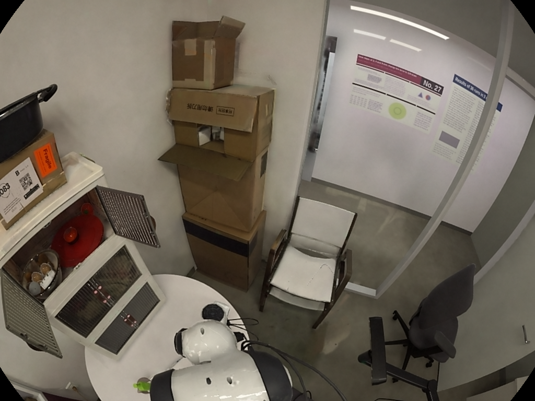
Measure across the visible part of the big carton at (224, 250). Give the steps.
True span ≈ 62.3 cm
Edge pixels: (191, 251), (262, 249)
Apparent span = √((262 − 191)² + (251 − 249)²) = 71 px
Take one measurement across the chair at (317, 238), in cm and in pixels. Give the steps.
True span ≈ 66.7 cm
Edge pixels: (299, 297), (329, 204)
Apparent span = √((329 − 299)² + (297 − 204)²) = 98 px
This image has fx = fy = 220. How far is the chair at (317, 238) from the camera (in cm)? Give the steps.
Depth = focal length × true span ÷ apparent span = 220 × 66.7 ÷ 98 = 149.7 cm
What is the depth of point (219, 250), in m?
1.585
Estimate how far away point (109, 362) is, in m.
0.657
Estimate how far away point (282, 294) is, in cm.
145.8
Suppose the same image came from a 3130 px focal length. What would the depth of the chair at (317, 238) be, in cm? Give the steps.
Depth = focal length × true span ÷ apparent span = 3130 × 66.7 ÷ 98 = 2130.3 cm
